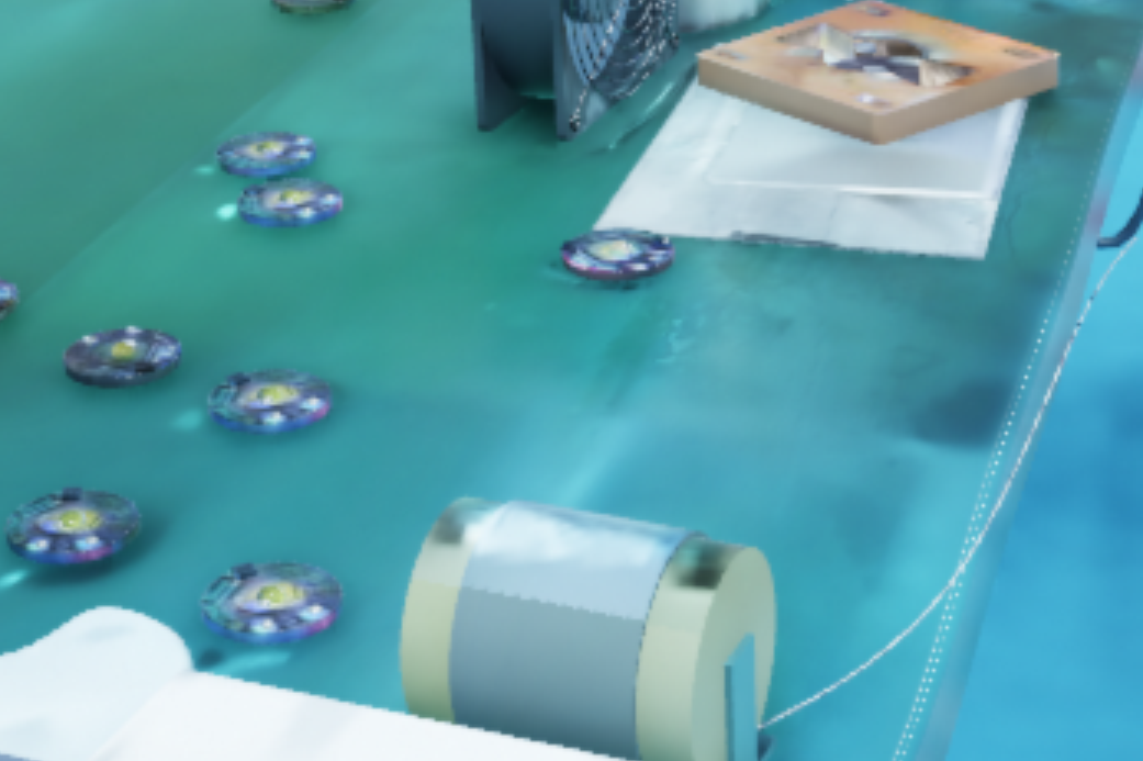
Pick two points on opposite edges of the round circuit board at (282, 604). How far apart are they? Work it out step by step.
Real span ≈ 4.0 cm
Opposite edges: (201, 604), (341, 604)
Span in the image = 341 − 201 = 140 px
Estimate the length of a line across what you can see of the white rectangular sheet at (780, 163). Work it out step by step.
Real span ≈ 13.6 cm
Opposite edges: (646, 154), (1004, 178)
Span in the image = √((1004 − 646)² + (178 − 154)²) = 359 px
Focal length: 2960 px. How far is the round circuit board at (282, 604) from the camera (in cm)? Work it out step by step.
Depth = focal length × real span / span in the image = 2960 × 4.0 / 140 = 84.6 cm
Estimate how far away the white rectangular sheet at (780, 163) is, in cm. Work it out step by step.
Depth = focal length × real span / span in the image = 2960 × 13.6 / 359 = 112.1 cm
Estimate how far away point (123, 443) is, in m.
0.95
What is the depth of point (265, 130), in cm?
121.9
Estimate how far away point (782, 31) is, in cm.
124.6
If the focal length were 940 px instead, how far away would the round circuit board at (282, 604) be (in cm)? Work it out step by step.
Depth = focal length × real span / span in the image = 940 × 4.0 / 140 = 26.9 cm
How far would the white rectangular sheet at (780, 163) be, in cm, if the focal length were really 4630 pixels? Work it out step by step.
Depth = focal length × real span / span in the image = 4630 × 13.6 / 359 = 175.4 cm
